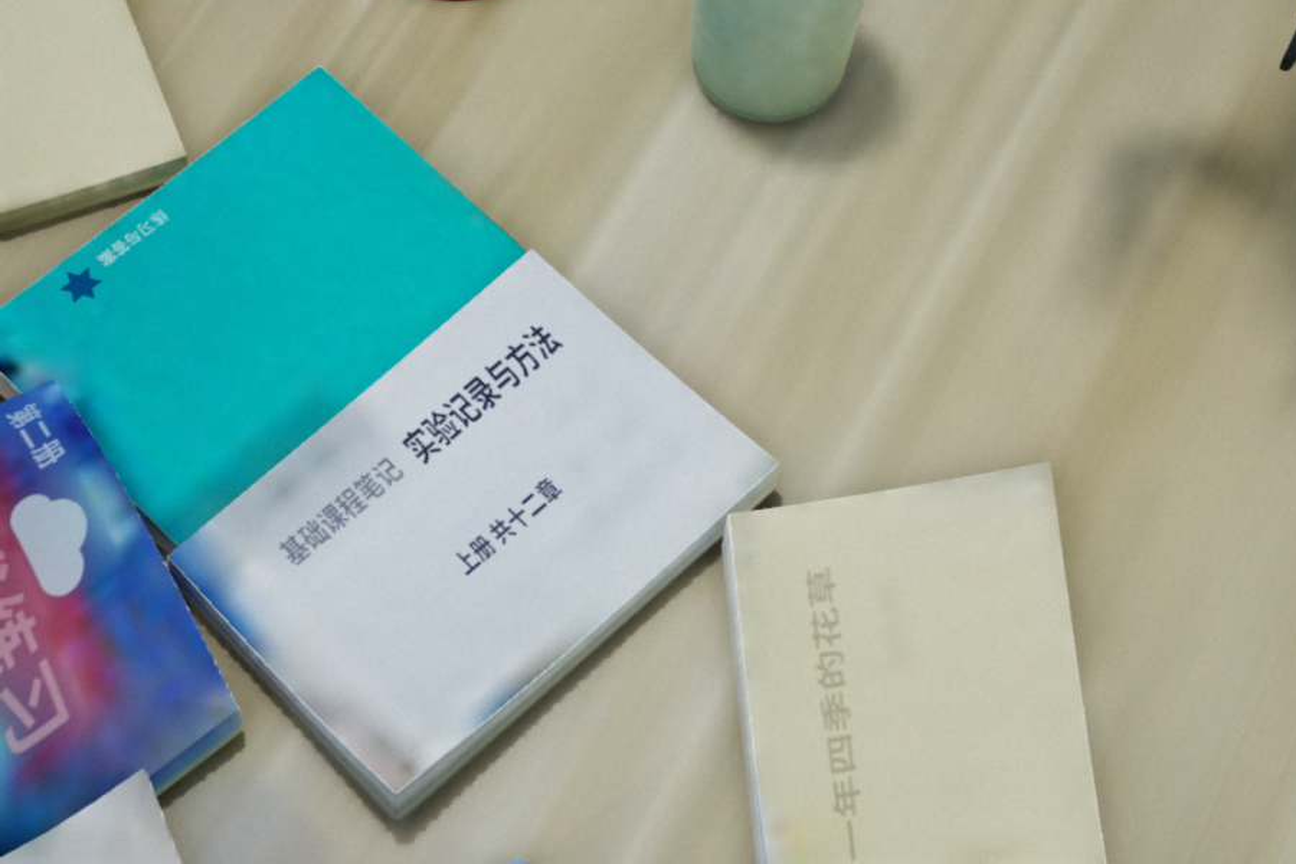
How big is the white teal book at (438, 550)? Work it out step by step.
True size ≈ 20.7 cm
Opposite edges: (276, 695), (654, 359)
Apparent size = √((654 - 276)² + (695 - 359)²) = 506 px
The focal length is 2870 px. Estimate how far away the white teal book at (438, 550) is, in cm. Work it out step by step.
Depth = focal length · true size / apparent size = 2870 · 20.7 / 506 = 117.4 cm
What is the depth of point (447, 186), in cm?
119.6
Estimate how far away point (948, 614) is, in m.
1.115
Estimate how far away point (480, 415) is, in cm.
114.3
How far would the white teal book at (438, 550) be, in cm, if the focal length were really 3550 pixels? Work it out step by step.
Depth = focal length · true size / apparent size = 3550 · 20.7 / 506 = 145.2 cm
